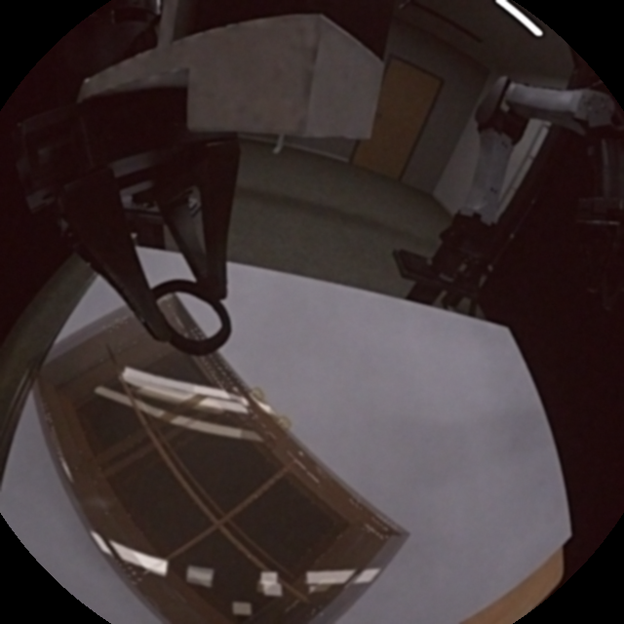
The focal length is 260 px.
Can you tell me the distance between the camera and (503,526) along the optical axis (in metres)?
0.179

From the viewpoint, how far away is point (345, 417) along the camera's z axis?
0.831 feet

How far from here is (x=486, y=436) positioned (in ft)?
0.897

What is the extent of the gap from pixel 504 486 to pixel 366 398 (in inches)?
9.94

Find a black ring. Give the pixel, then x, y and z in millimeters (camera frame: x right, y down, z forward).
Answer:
(210, 346), at (-45, 15, 107)

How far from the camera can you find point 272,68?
0.94 inches

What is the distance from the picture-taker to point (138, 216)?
0.372m

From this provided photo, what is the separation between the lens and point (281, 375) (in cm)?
26.8

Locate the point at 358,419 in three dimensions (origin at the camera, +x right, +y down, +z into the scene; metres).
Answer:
(0.050, 0.116, 0.255)

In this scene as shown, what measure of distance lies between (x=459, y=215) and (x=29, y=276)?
1.468 m

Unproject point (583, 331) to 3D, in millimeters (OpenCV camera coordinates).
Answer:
(1210, 89, 673)

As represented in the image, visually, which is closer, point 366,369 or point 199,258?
point 199,258

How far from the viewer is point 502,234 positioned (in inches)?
42.87

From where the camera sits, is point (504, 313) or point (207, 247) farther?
point (504, 313)

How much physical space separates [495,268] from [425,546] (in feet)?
5.399

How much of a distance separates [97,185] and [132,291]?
4.0cm

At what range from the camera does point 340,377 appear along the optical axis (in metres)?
0.286
